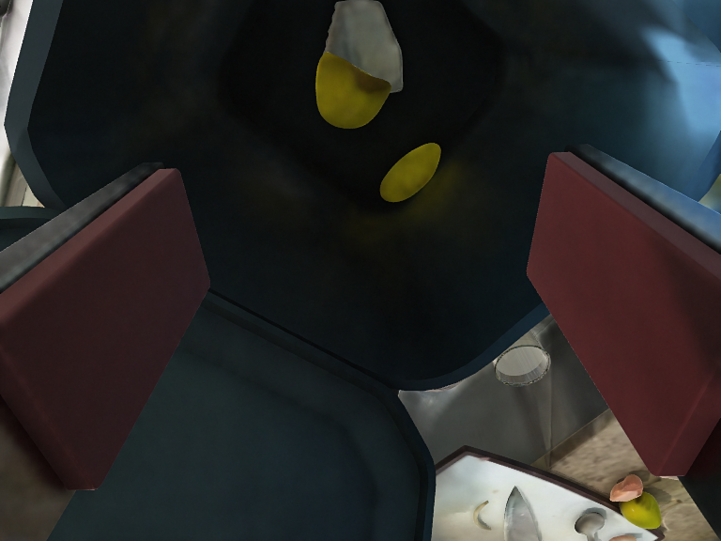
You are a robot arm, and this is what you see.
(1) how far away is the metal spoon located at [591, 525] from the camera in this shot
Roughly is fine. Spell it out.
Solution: twenty-three inches
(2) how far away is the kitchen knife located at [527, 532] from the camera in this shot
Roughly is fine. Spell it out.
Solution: twenty-three inches
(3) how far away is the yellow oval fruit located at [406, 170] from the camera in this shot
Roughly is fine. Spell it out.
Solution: twelve inches
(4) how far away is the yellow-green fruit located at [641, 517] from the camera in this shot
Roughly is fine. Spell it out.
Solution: twenty-one inches
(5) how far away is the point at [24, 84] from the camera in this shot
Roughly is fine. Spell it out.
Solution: four inches
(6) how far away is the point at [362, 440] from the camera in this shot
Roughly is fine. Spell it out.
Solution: six inches
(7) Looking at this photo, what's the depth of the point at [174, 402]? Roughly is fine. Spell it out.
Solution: five inches
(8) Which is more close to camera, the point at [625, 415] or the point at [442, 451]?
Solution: the point at [625, 415]
